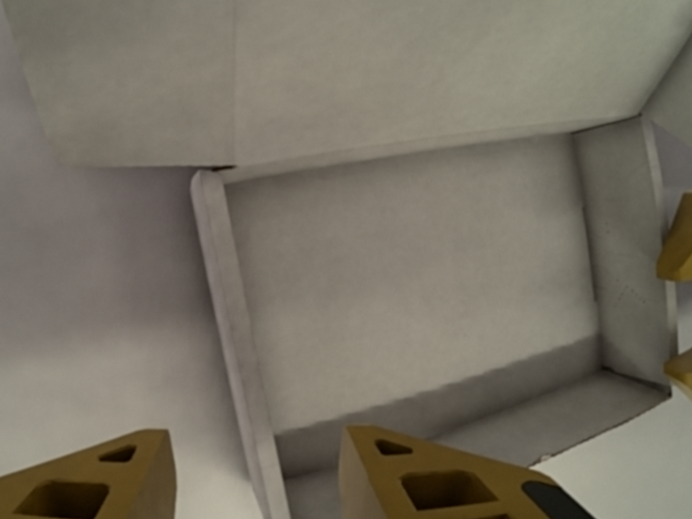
Distance of the spot at column 615, row 117 from camera < 390 mm? Reply YES or NO.
YES

How far from the camera would you say the spot at column 346, row 92 is, in mm?
119 mm

depth check: the spot at column 546, row 68 vs the spot at column 441, row 273, which is farther
the spot at column 441, row 273

Could you estimate how far the spot at column 176, row 457 is from the camera, in mm?
164 mm

Measure how far the spot at column 176, row 457 and the spot at column 546, row 68 are from each other. Measure in mm.
157 mm

Where along the depth axis is the spot at column 382, row 209, counting from the camera, in mm?
182 mm

Camera-to-spot at column 465, row 284 range, in mm?
193 mm

